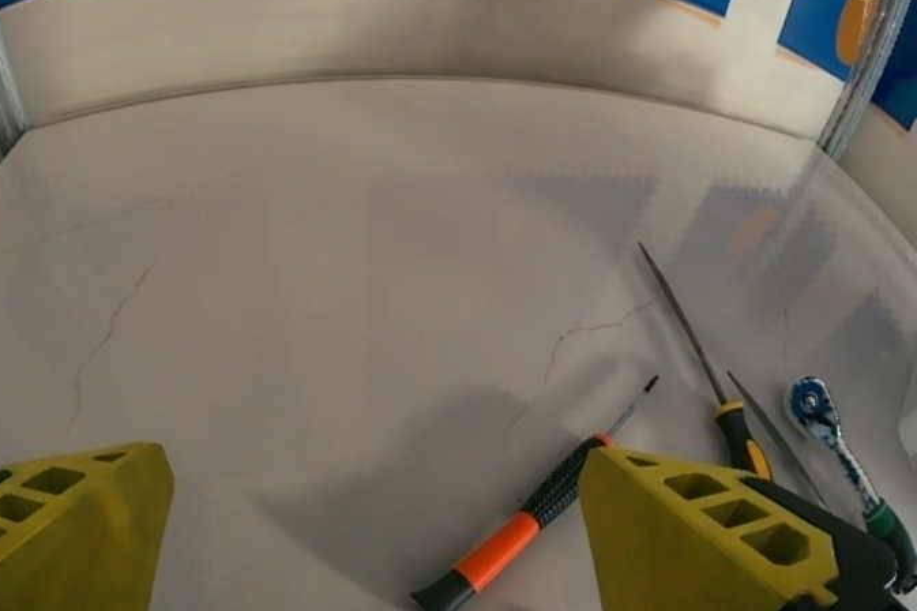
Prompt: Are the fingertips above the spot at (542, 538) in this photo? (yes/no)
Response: yes

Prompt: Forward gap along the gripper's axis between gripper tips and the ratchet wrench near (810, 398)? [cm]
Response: 5.2

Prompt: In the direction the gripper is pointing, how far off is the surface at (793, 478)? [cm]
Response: 2.8

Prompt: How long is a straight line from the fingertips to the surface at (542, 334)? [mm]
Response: 133

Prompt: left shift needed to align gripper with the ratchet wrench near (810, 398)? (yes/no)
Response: no

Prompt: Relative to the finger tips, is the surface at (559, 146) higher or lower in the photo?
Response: higher

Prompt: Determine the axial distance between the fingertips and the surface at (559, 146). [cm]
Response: 27.6

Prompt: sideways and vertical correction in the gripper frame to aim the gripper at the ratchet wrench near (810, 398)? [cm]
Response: 22.2 to the right, 4.0 down

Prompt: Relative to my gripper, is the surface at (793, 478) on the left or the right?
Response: right

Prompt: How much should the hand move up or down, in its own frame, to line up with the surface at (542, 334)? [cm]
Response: 2.6 down

